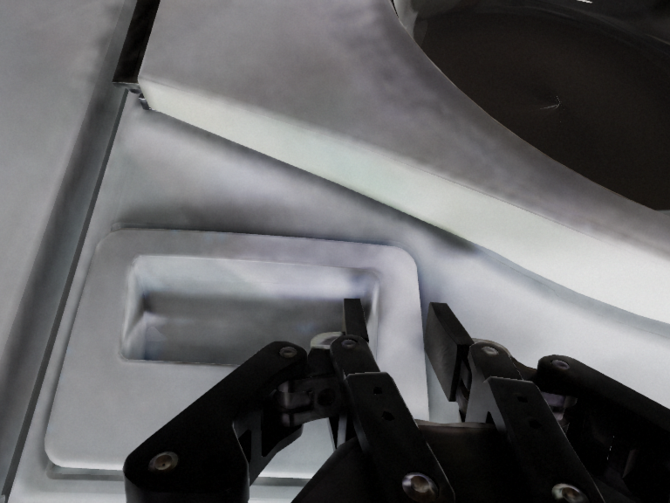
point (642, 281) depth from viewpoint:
0.178 metres.
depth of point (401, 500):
0.069 metres.
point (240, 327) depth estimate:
0.188 metres.
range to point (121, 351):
0.158 metres.
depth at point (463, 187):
0.174 metres.
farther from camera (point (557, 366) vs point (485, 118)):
Point (485, 118).
